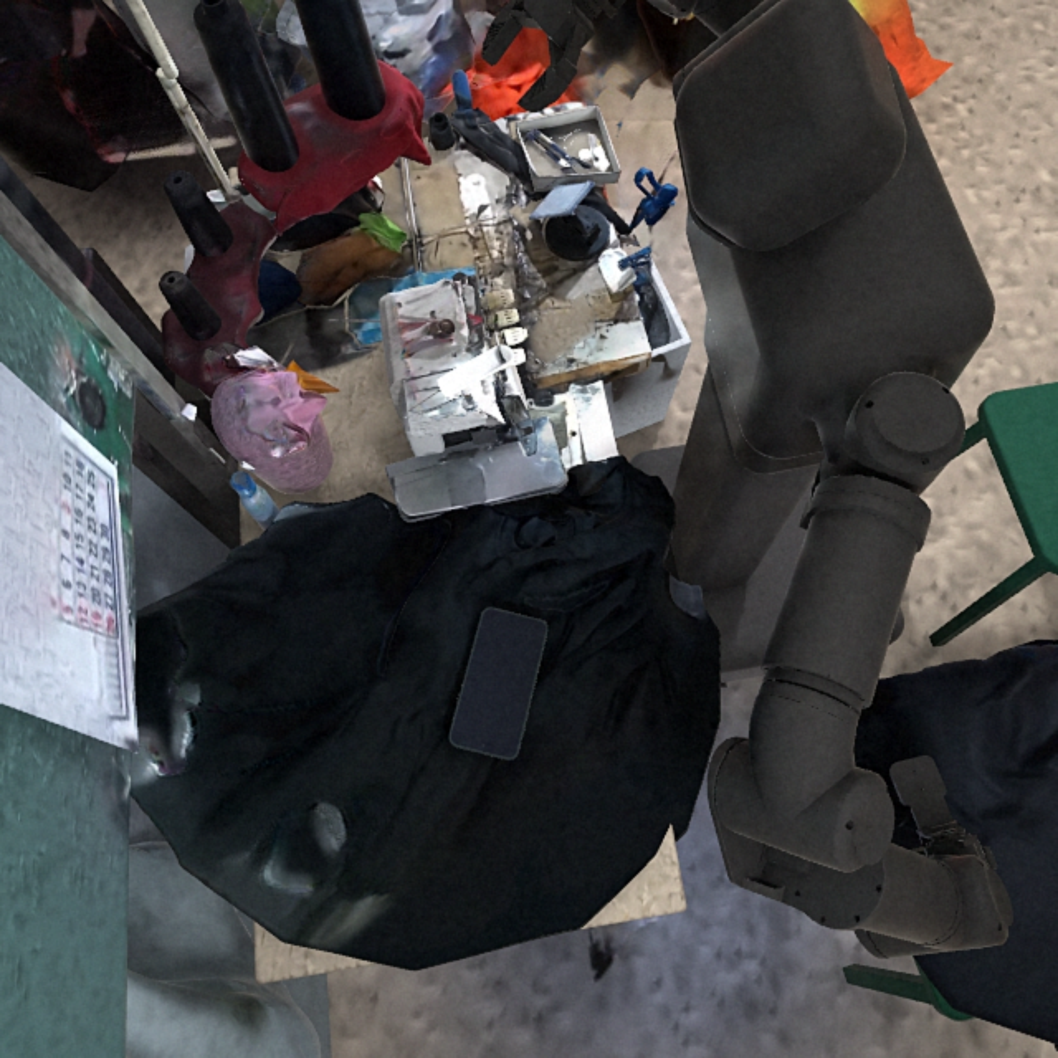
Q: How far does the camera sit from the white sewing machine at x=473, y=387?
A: ~37.3 in.
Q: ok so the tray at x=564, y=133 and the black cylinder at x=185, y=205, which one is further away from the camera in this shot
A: The tray.
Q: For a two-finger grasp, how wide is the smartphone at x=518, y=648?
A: ~3.1 in.
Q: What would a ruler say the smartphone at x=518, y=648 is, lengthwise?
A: ~6.2 in.
